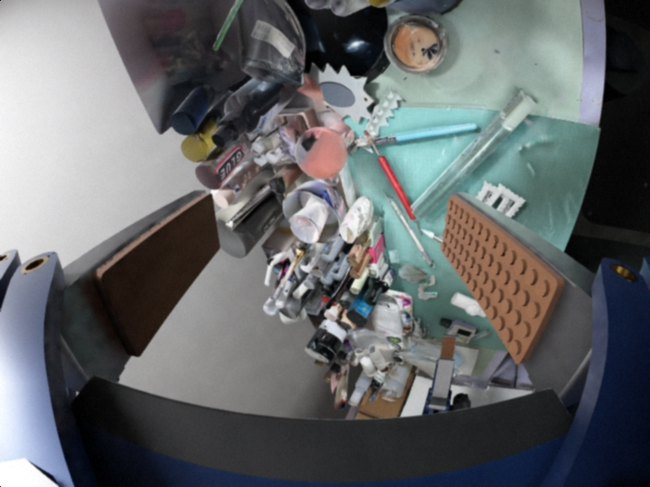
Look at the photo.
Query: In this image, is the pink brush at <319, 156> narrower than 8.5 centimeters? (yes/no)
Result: yes
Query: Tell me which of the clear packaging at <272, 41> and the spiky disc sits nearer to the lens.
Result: The clear packaging, it seems.
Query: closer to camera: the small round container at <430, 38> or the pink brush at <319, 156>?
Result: It looks like the small round container is nearer.
